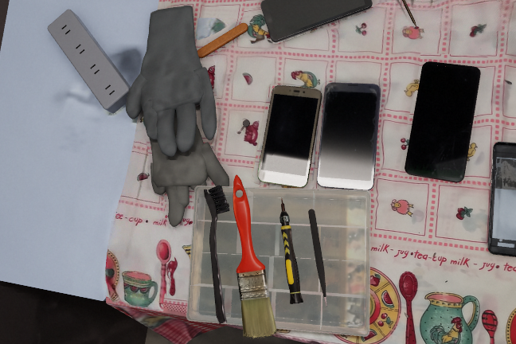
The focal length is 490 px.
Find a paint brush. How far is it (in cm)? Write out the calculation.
Pixel: (256, 289)
Opposite edges: (233, 189), (260, 336)
Apparent size = √((260 - 233)² + (336 - 189)²) = 149 px
Physical size ≈ 19.4 cm
Depth = focal length × physical size / apparent size = 490 × 19.4 / 149 = 63.8 cm
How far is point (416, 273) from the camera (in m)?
0.655
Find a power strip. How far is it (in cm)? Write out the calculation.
Pixel: (77, 37)
Opposite edges: (77, 71), (104, 51)
Apparent size = √((104 - 77)² + (71 - 51)²) = 34 px
Physical size ≈ 5.4 cm
Depth = focal length × physical size / apparent size = 490 × 5.4 / 34 = 77.8 cm
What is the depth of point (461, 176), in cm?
65.5
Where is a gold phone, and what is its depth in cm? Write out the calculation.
Pixel: (289, 147)
Opposite edges: (281, 185), (297, 86)
Apparent size = √((297 - 281)² + (185 - 86)²) = 100 px
Physical size ≈ 14.9 cm
Depth = focal length × physical size / apparent size = 490 × 14.9 / 100 = 73.0 cm
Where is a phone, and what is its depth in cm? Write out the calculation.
Pixel: (343, 118)
Opposite edges: (321, 133), (377, 137)
Apparent size = √((377 - 321)² + (137 - 133)²) = 56 px
Physical size ≈ 7.9 cm
Depth = focal length × physical size / apparent size = 490 × 7.9 / 56 = 69.1 cm
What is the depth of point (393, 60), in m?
0.702
